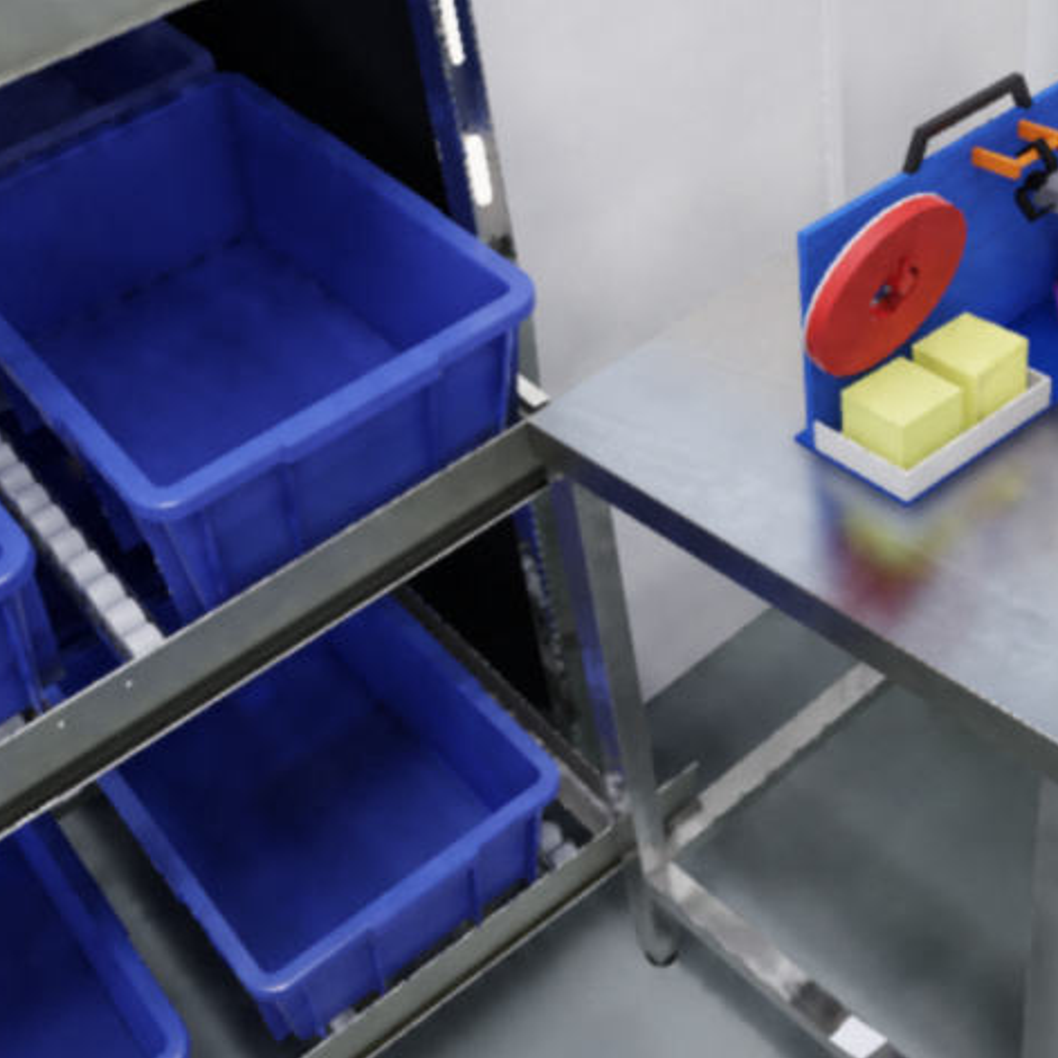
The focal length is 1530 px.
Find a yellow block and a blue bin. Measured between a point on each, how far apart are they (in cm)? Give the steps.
Yellow block: at (926, 403), depth ~ 107.4 cm
Blue bin: at (178, 349), depth ~ 142.0 cm
Difference in the image plane ~ 57.7 cm
Depth difference = 142.0 - 107.4 = 34.6 cm
Distance = sqrt(difference in the image plane**2 + depth difference**2) = sqrt(57.7**2 + 34.6**2) = 67.3 cm
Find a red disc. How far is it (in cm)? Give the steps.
Pixel: (832, 342)
Edges: (821, 368), (945, 202)
Apparent size = sqrt((945 - 821)**2 + (368 - 202)**2) = 207 px
Physical size ~ 13.7 cm
Depth = focal length * physical size / apparent size = 1530 * 13.7 / 207 = 101.3 cm
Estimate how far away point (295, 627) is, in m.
1.243
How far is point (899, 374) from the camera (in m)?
1.106
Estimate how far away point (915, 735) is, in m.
1.840
